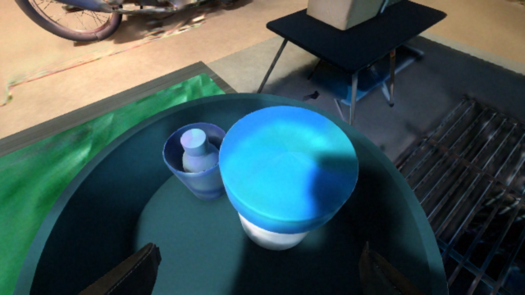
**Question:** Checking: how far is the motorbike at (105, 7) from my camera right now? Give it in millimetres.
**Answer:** Close to 1359 mm.

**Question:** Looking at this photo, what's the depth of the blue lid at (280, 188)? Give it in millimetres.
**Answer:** Somewhere near 116 mm.

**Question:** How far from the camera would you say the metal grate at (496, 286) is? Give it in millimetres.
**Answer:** It's 676 mm away.

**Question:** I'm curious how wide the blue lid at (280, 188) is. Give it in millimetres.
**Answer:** Roughly 82 mm.

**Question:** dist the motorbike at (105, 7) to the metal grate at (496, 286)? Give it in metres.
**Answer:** The distance is about 2.302 m.

